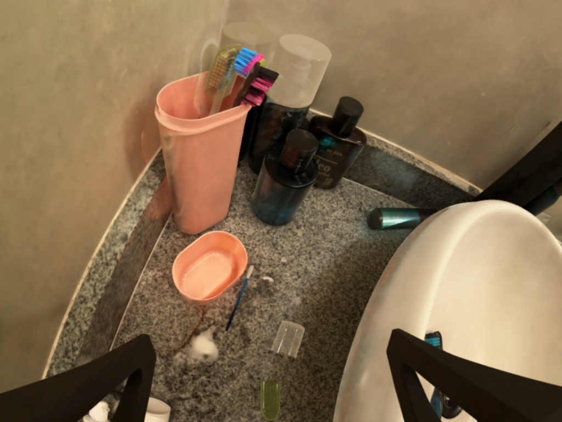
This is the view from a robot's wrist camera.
Determine how far the end effector tips are from the dark blue bottle @ (284,199). I need it in millimeters. Answer in JSON.
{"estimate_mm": 166}
Relative to the TCP, is the spot at pixel (516,106) off to the right? Answer in JSON.
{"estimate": true}
Am I, at my fingertips, closer than 92 millimeters to the toothbrush @ (261,83)? Answer in JSON.
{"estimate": false}
